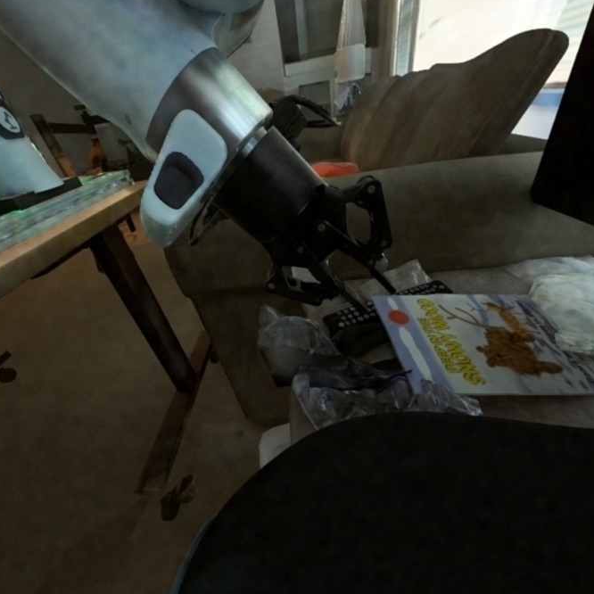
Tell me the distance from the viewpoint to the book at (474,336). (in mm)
Around 322 millimeters.
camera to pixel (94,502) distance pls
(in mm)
Around 813 millimeters.
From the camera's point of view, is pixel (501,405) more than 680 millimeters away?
No.
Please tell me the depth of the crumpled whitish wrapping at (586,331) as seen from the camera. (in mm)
Around 334 millimeters.
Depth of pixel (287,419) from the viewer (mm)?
Around 904 millimeters.
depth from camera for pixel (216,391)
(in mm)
Around 1116 millimeters.
